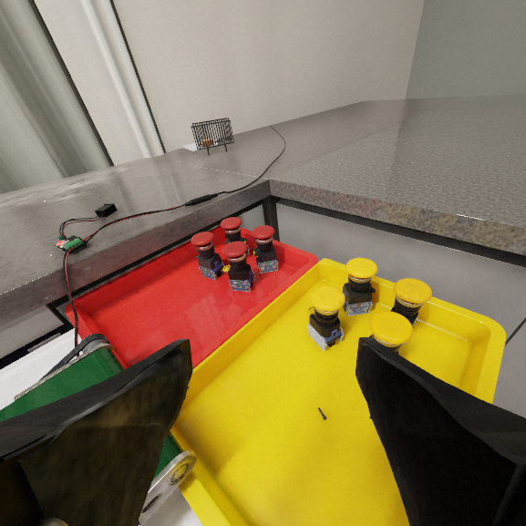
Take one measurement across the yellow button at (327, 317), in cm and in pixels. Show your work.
Actual size ≈ 3.5 cm
Edges: (309, 317), (339, 318)
Apparent size = sqrt((339 - 309)^2 + (318 - 317)^2) = 30 px
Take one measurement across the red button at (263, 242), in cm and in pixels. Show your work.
Actual size ≈ 8.1 cm
Edges: (261, 225), (267, 272)
Apparent size = sqrt((267 - 261)^2 + (272 - 225)^2) = 47 px
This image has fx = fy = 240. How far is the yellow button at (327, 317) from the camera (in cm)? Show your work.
Depth = focal length * actual size / apparent size = 240 * 3.5 / 30 = 28.0 cm
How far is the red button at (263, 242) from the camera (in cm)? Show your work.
Depth = focal length * actual size / apparent size = 240 * 8.1 / 47 = 41.4 cm
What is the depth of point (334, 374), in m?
0.270
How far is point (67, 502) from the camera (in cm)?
4.4
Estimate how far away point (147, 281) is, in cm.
42.6
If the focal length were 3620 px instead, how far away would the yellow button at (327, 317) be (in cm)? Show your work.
Depth = focal length * actual size / apparent size = 3620 * 3.5 / 30 = 422.3 cm
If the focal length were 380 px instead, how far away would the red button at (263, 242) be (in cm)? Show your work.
Depth = focal length * actual size / apparent size = 380 * 8.1 / 47 = 65.5 cm
